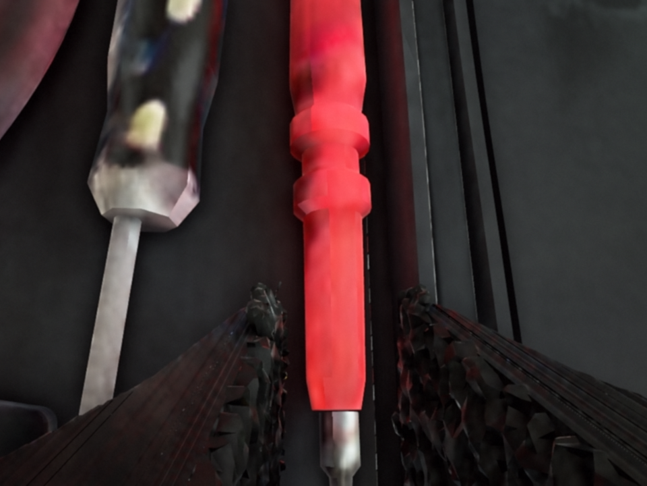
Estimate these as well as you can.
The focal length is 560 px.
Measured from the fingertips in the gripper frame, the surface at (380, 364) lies 10 mm to the right, 23 mm down and 23 mm forward.
